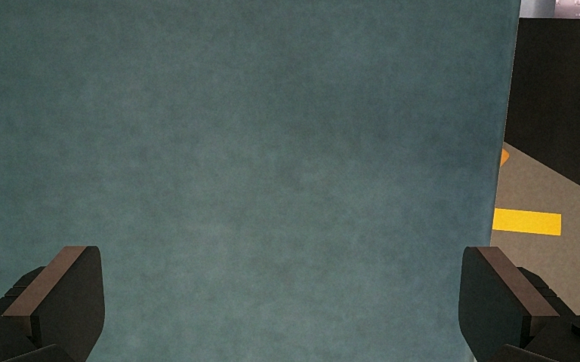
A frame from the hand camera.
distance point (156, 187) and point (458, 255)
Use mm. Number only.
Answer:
231
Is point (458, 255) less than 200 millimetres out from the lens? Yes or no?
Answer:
No.
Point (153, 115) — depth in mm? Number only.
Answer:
443
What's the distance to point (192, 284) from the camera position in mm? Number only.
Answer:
477
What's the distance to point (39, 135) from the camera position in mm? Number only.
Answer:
446
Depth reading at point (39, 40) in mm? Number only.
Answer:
429
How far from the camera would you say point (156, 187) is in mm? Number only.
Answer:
457
